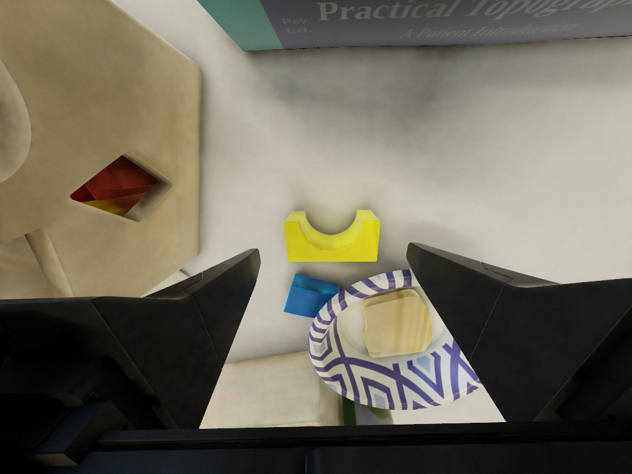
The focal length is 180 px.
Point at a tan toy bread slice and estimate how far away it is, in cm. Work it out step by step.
Location: (399, 310)
Endpoints: (364, 326), (430, 318)
Span in the image = √((430 - 364)² + (326 - 318)²) = 66 px
True span ≈ 5.7 cm
Depth = focal length · true span / span in the image = 180 · 5.7 / 66 = 15.5 cm
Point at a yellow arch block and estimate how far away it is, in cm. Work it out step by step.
Location: (302, 244)
Endpoints: (285, 235), (378, 235)
Span in the image = 378 - 285 = 93 px
True span ≈ 5.9 cm
Depth = focal length · true span / span in the image = 180 · 5.9 / 93 = 11.4 cm
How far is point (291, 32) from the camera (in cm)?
9.1
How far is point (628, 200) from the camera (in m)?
0.124
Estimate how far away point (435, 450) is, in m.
0.024
